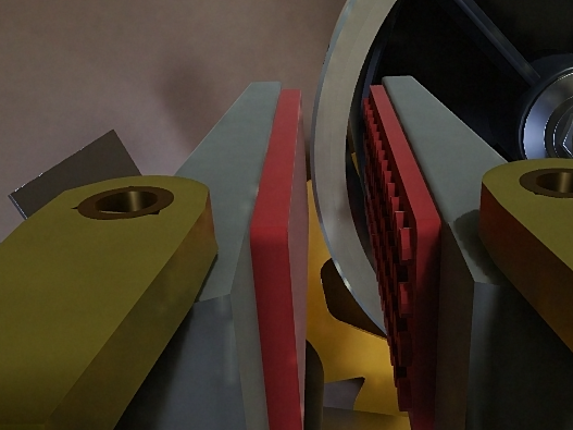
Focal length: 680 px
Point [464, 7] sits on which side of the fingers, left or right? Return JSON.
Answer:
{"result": "right"}
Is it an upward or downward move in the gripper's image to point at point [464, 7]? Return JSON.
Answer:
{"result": "up"}
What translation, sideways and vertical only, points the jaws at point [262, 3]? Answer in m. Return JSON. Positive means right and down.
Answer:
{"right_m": -0.016, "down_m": -0.015}
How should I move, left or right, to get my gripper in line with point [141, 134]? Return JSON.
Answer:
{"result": "left"}
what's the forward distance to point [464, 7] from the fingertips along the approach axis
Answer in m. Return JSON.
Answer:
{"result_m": 0.007}
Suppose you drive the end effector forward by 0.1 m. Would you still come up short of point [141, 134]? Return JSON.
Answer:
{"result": false}
